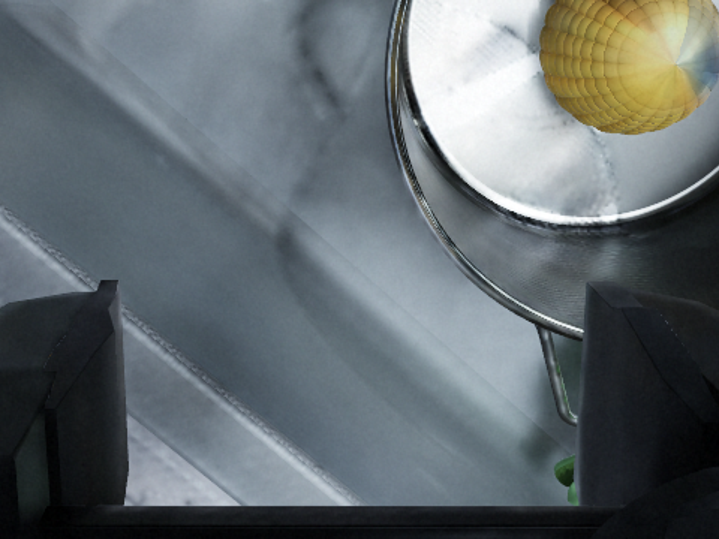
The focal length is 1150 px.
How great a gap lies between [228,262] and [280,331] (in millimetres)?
19

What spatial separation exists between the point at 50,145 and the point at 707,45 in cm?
12.5

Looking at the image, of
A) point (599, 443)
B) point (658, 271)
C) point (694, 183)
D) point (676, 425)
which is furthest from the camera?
point (694, 183)

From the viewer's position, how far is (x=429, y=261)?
267 mm

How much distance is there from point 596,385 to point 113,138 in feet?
0.494

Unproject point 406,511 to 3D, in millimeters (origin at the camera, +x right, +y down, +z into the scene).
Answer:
(4, 19, 92)

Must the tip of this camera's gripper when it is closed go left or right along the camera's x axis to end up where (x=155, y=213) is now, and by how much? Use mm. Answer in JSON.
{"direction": "left", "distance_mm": 41}

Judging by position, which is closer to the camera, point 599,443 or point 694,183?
point 599,443

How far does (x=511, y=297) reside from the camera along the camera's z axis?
200mm

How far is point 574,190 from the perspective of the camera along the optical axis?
0.853ft

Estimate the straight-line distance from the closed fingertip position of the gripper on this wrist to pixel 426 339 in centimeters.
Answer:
14.4

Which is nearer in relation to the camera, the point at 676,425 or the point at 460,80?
the point at 676,425

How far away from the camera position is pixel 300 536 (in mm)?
89

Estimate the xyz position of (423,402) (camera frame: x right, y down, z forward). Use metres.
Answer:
(0.015, 0.030, 0.263)

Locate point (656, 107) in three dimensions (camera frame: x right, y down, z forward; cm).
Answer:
(5.6, -3.0, 21.7)

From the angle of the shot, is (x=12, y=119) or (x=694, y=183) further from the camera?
(x=694, y=183)

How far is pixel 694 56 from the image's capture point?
21.1 cm

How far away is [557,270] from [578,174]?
34 mm

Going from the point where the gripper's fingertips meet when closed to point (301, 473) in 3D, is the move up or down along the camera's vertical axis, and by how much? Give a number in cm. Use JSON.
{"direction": "down", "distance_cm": 2.4}

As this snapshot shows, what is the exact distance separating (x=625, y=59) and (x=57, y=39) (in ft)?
0.397

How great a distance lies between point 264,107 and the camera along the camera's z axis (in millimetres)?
256

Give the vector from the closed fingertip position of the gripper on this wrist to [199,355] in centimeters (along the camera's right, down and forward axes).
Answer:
(-2.8, 0.3, 7.6)

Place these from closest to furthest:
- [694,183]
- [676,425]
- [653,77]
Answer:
[676,425]
[653,77]
[694,183]

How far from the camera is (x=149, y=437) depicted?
208 mm

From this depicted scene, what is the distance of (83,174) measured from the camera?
22.2 centimetres

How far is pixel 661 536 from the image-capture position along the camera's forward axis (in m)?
0.073

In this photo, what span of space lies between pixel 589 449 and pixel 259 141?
0.492 ft
